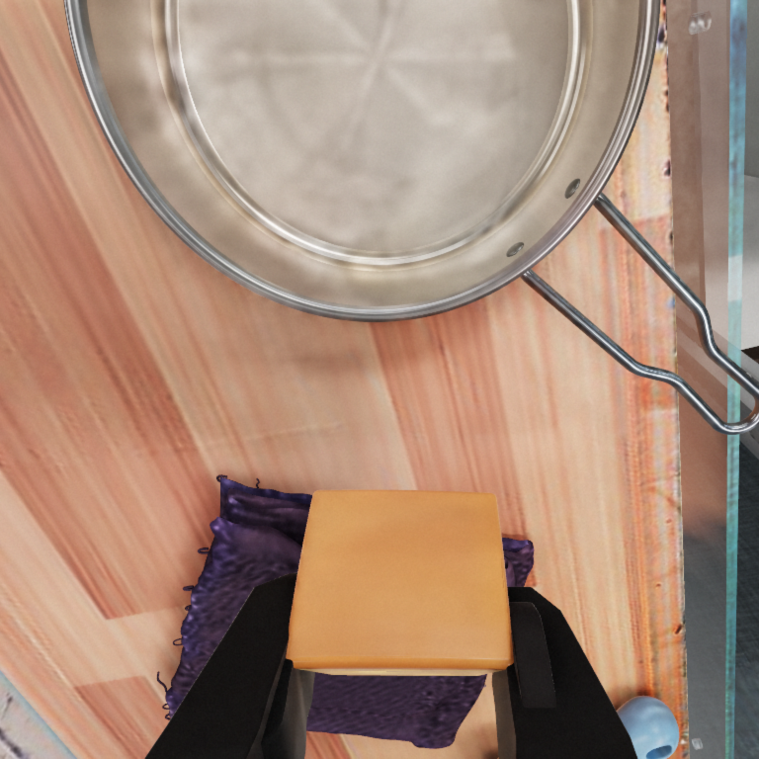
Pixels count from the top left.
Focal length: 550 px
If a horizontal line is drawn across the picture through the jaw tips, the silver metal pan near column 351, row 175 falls above it.
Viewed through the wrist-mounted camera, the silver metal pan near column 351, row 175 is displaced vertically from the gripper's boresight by 80 mm up.
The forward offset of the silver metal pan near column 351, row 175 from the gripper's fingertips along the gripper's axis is 60 mm.
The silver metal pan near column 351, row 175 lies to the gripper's left.
